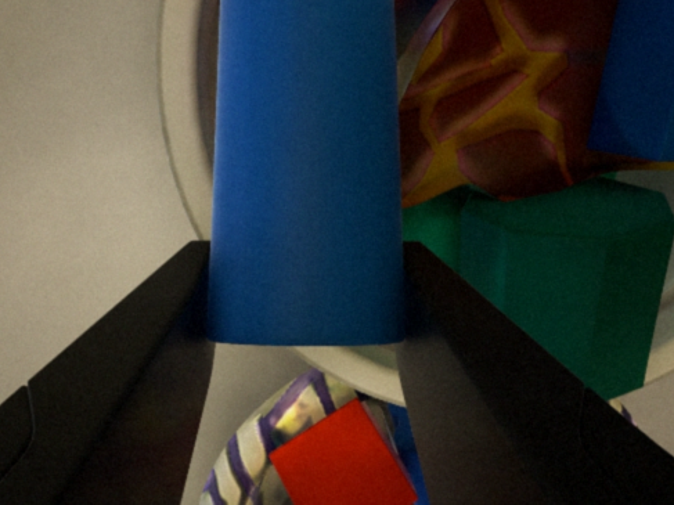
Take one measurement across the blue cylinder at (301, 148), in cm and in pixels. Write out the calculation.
Physical size ≈ 2.7 cm
Edge pixels: (214, 148), (399, 148)
Size in the image = 399 - 214 = 185 px
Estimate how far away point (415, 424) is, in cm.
6.5
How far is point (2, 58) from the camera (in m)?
0.149
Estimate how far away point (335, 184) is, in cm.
6.0
